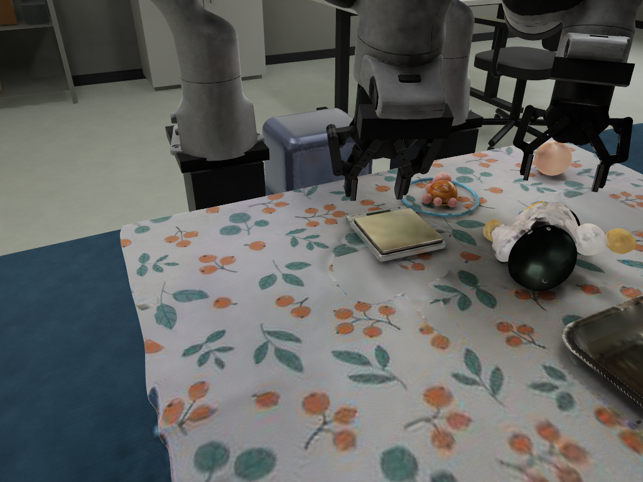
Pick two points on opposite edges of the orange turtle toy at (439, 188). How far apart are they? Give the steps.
Actual span ~ 5.4 cm
Endpoints: (425, 187), (456, 190)
Span in the image = sqrt((456 - 425)**2 + (190 - 187)**2) = 31 px
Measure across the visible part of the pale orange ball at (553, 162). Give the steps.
Actual span ~ 6.2 cm
Endpoints: (553, 140), (553, 175)
Span in the image = 175 - 140 = 35 px
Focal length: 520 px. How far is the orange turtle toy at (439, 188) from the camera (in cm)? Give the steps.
Depth = focal length * actual span / span in the image = 520 * 5.4 / 31 = 90.6 cm
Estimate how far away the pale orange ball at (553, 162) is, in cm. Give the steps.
Depth = focal length * actual span / span in the image = 520 * 6.2 / 35 = 92.1 cm
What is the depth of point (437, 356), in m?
0.566
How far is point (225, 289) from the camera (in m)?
0.669
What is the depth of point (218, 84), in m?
0.921
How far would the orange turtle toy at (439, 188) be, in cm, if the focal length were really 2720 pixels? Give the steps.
Depth = focal length * actual span / span in the image = 2720 * 5.4 / 31 = 473.8 cm
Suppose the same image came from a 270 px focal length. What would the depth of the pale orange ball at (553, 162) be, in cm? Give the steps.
Depth = focal length * actual span / span in the image = 270 * 6.2 / 35 = 47.8 cm
